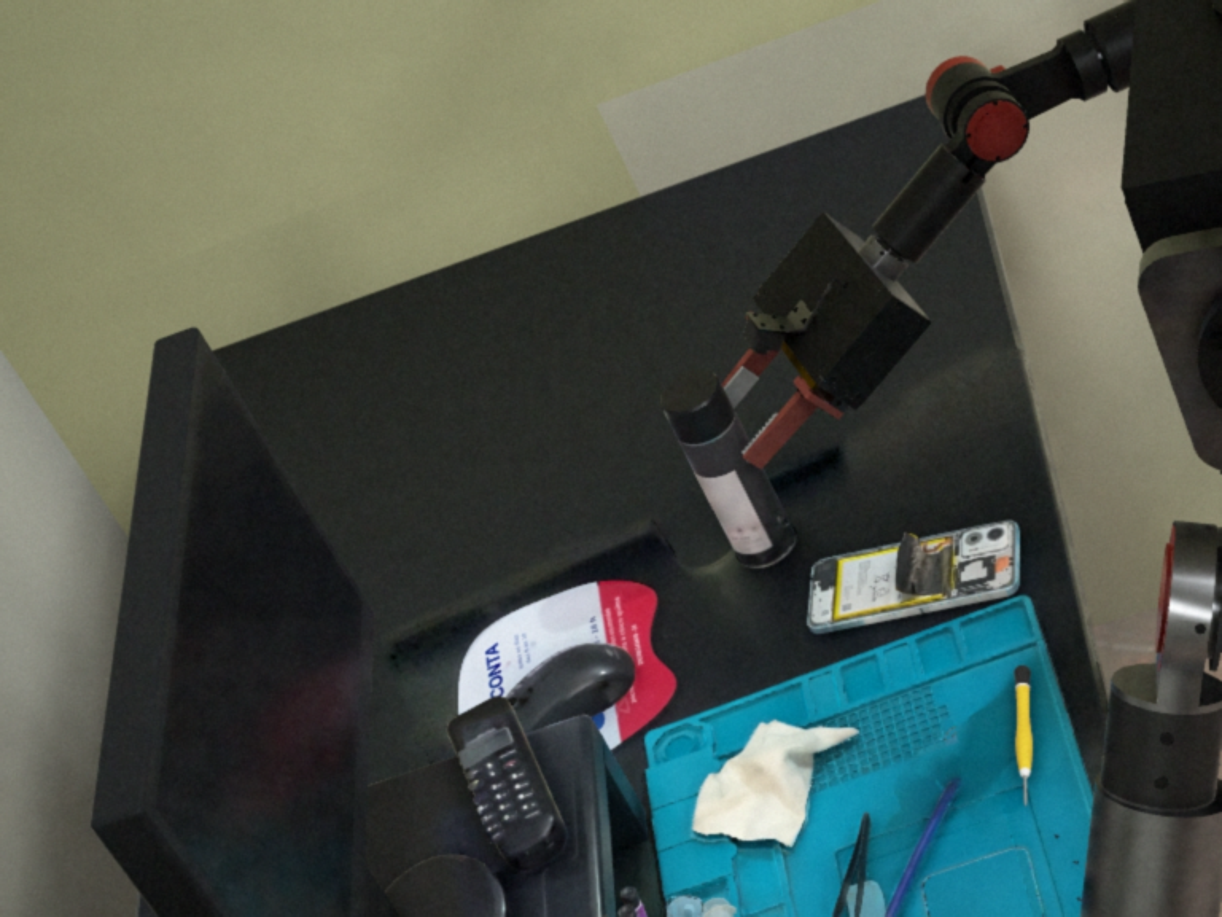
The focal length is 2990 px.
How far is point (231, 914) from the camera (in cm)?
168.6
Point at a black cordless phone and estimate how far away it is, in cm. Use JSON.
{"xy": [513, 825], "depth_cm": 203.1}
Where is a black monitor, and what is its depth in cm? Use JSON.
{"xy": [199, 792], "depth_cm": 169.9}
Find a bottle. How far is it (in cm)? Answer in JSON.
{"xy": [723, 479], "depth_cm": 227.3}
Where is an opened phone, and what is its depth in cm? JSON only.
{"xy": [944, 556], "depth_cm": 224.7}
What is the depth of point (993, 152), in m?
2.212
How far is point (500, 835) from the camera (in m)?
2.028
